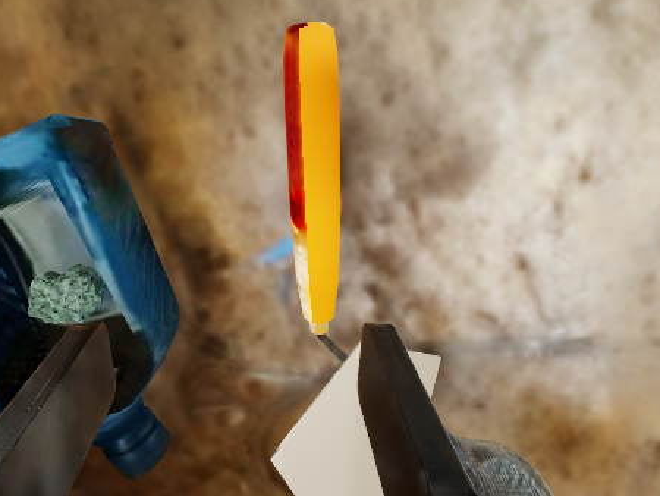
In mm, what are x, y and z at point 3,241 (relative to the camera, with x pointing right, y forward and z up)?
(-202, 196, 6)

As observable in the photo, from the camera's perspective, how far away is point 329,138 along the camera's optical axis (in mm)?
180

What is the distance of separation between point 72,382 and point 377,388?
5.9cm

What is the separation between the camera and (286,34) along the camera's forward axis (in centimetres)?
16.4

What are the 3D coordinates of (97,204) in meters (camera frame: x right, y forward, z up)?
(-0.119, 0.165, 0.024)

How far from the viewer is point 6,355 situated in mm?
190

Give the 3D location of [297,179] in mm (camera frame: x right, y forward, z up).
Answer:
(-20, 188, 39)

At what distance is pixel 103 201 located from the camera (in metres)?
0.168

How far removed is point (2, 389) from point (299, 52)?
235 mm

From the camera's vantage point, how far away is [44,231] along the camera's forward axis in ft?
0.646

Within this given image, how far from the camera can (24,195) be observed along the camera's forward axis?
17.5cm

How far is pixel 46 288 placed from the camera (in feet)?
0.613

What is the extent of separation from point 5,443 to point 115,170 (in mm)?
171

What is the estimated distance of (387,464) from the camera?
7.6cm

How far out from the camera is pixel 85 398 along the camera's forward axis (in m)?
0.073
